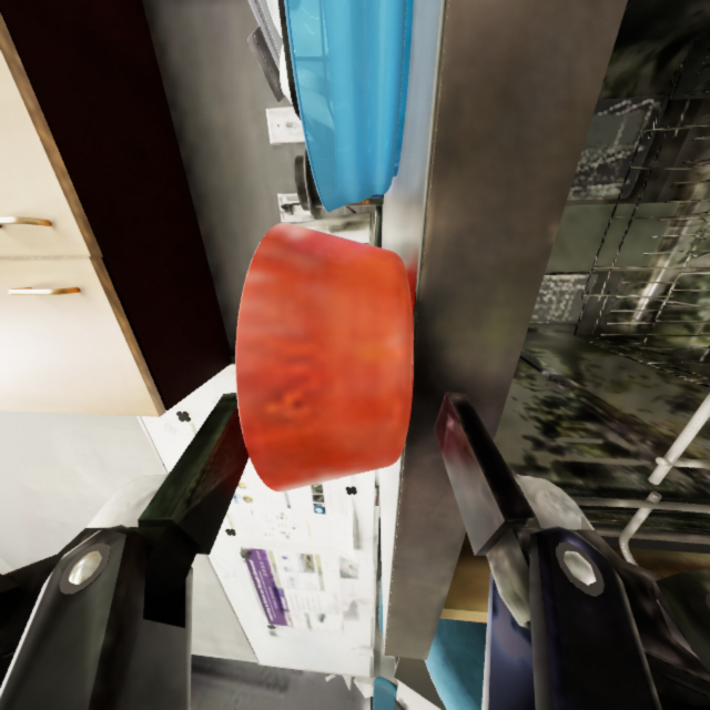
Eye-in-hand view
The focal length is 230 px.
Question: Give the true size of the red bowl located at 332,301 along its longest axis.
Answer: 8.6 cm

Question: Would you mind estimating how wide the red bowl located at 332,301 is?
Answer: 4.9 cm

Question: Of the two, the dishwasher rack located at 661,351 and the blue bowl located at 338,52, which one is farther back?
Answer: The dishwasher rack

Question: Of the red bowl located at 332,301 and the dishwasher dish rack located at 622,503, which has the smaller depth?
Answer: The red bowl

